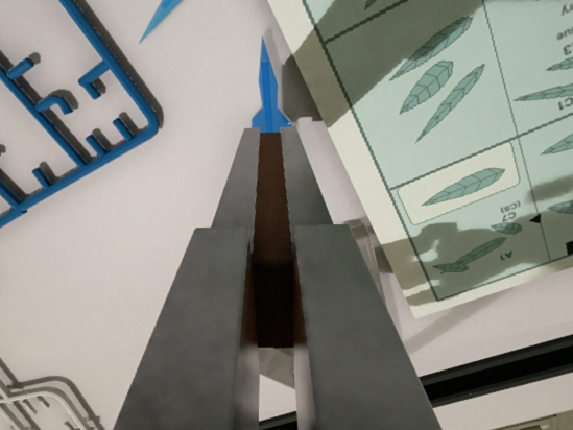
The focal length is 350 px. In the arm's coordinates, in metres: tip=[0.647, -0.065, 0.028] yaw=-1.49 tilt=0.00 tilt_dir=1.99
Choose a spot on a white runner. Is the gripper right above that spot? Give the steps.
White runner: at (47, 389)
Going straight down, the gripper lands at: (270, 136)
Error right in the picture: about -0.102 m
Error up in the picture: about -0.114 m
Picture right, in the arm's axes = (cos(yaw), sin(yaw)) = (cos(-1.49), sin(-1.49)) = (0.081, -0.997)
Picture up, in the arm's axes = (-sin(yaw), cos(yaw)) = (0.997, 0.081)
Move = error right * picture right + error up * picture up = -0.102 * (0.081, -0.997) + (-0.114) * (0.997, 0.081) = (-0.122, 0.092) m
Goal = tip + move = (0.647, -0.065) + (-0.122, 0.092) = (0.525, 0.027) m
Distance to move = sqrt((-0.122)^2 + 0.092^2) = 0.153 m
Lined up (within 0.02 m)? 0.153 >= 0.02, so no
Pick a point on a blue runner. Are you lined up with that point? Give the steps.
Blue runner: at (44, 104)
Going straight down, the gripper lands at: (270, 136)
Error right in the picture: about -0.063 m
Error up in the picture: about 0.011 m
Picture right, in the arm's axes = (cos(yaw), sin(yaw)) = (cos(-1.49), sin(-1.49)) = (0.081, -0.997)
Picture up, in the arm's axes = (-sin(yaw), cos(yaw)) = (0.997, 0.081)
Move = error right * picture right + error up * picture up = -0.063 * (0.081, -0.997) + 0.011 * (0.997, 0.081) = (0.006, 0.064) m
Goal = tip + move = (0.647, -0.065) + (0.006, 0.064) = (0.653, -0.001) m
Distance to move = sqrt(0.006^2 + 0.064^2) = 0.064 m
Lined up (within 0.02 m)? 0.064 >= 0.02, so no
